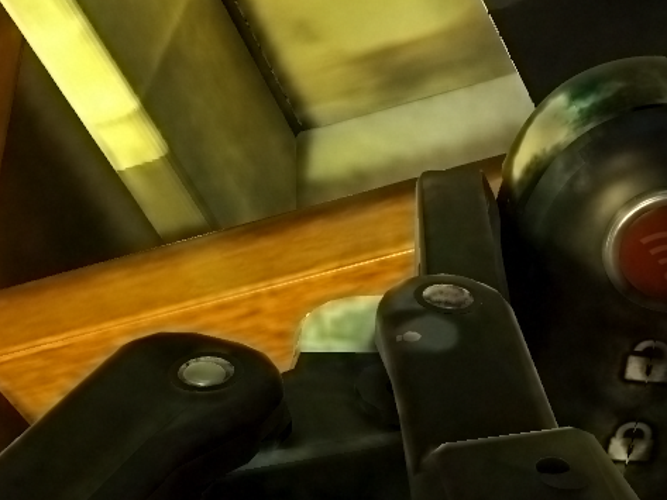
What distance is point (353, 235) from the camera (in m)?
0.258

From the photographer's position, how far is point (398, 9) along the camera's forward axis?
1.219 ft

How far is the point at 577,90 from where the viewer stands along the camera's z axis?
0.154 m

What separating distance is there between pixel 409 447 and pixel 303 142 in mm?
285

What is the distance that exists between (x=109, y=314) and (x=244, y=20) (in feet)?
0.409

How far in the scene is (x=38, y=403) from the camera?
0.922 feet

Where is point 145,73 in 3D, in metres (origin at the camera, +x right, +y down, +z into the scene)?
(-0.037, -0.034, 0.303)

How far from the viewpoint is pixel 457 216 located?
0.503 feet

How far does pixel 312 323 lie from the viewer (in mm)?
139

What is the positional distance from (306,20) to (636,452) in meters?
0.224

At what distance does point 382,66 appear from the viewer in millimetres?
385

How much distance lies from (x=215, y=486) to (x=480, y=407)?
21 millimetres

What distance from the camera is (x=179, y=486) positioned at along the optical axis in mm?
111

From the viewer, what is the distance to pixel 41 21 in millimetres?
278

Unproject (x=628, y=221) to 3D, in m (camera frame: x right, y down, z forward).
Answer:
(0.029, -0.003, 0.150)

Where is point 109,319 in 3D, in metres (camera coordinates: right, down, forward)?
(-0.039, 0.012, 0.267)
